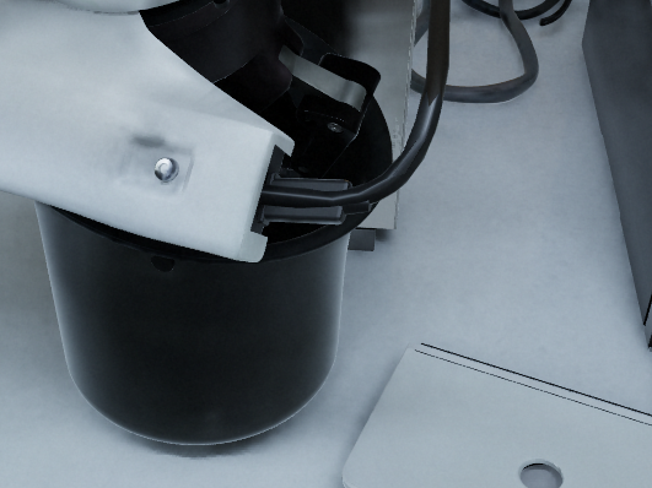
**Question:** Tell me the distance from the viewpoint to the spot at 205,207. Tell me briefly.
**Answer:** About 13.5 inches.

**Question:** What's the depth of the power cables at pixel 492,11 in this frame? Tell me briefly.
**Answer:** Approximately 36.1 inches.

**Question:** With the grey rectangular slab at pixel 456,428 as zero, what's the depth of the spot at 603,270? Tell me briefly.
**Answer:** Roughly 5.1 inches.

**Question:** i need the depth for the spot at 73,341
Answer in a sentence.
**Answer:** The camera is 21.9 inches from the spot at 73,341.

